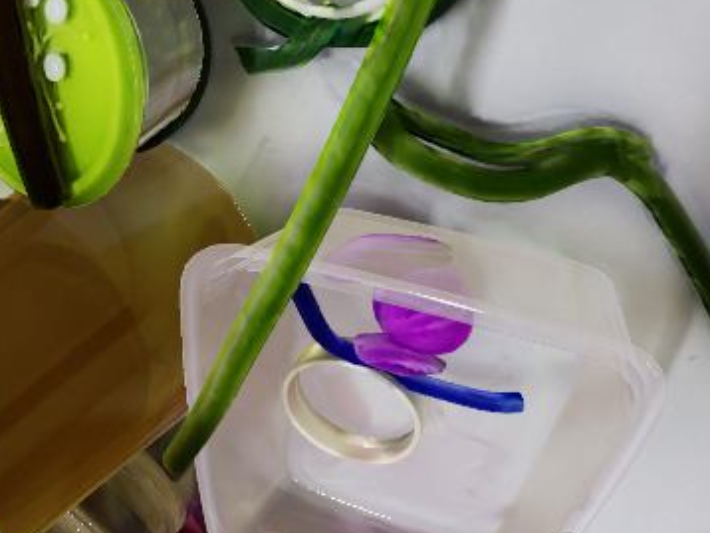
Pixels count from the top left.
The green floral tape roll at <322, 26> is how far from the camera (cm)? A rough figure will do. I'd estimate 14 cm.
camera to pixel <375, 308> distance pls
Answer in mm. 176 mm or so.
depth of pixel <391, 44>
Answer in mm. It's 107 mm away.
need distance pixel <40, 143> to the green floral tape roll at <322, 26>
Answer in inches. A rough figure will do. About 3 in, straight-line.
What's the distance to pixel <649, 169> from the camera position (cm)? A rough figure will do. Approximately 14 cm.
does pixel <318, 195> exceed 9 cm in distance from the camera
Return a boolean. True
